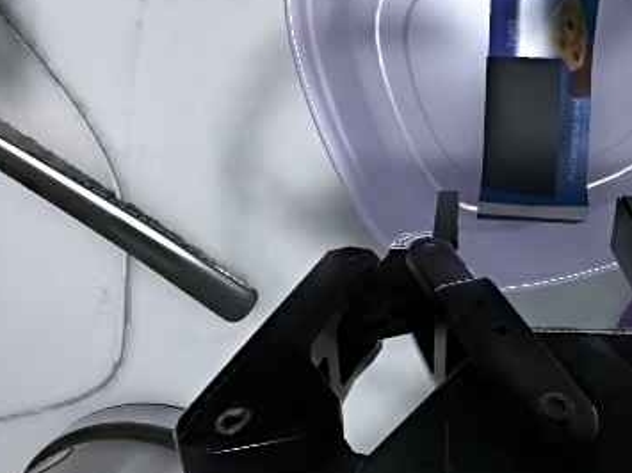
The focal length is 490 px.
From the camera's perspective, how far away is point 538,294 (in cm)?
22.6

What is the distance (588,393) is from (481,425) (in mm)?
20

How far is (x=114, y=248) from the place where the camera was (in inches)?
11.66

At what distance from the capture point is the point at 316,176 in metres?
0.247

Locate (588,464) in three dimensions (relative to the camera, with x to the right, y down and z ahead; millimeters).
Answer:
(40, 33, 65)

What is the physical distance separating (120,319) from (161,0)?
16.4 cm

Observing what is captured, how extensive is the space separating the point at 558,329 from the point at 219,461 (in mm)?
62

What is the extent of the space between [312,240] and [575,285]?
13.5cm

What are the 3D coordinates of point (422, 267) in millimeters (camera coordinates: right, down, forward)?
(26, 7, 112)

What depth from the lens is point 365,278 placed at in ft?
0.373

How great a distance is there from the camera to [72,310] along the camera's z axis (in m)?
0.316

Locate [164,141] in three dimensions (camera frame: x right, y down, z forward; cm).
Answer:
(-6.7, -4.9, 26.8)

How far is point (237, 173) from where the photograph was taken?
261 millimetres

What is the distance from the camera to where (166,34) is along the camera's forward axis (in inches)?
9.89

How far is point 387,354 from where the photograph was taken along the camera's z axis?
0.866 ft

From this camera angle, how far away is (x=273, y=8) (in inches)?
9.04
